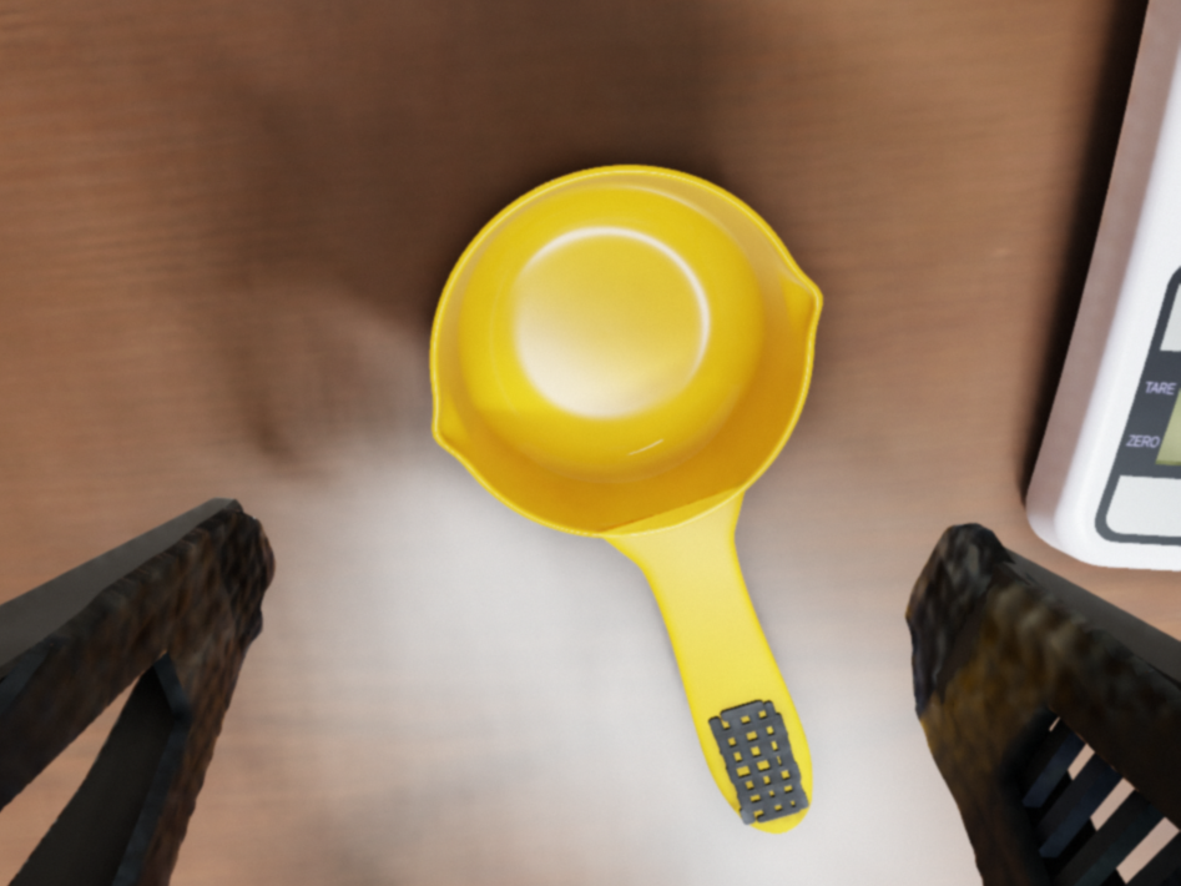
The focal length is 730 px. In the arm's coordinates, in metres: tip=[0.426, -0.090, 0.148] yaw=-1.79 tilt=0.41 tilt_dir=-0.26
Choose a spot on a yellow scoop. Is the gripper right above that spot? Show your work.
Yellow scoop: at (585, 362)
Where the gripper would land: (572, 462)
Gap right in the image ≈ 0.001 m
Gap up in the image ≈ 0.022 m
Image right, in the arm's axes = (cos(yaw), sin(yaw)) = (cos(-1.79), sin(-1.79)) = (-0.217, -0.976)
Image up, in the arm's axes = (-sin(yaw), cos(yaw)) = (0.976, -0.217)
Move = gap right * image right + gap up * image up = 0.001 * (-0.217, -0.976) + 0.022 * (0.976, -0.217) = (0.021, -0.006) m
Target = tip + move = (0.426, -0.090) + (0.021, -0.006) = (0.447, -0.096) m
Length of the move = sqrt(0.021^2 + (-0.006)^2) = 0.022 m
Lined up (within 0.02 m)? 0.022 >= 0.02, so no
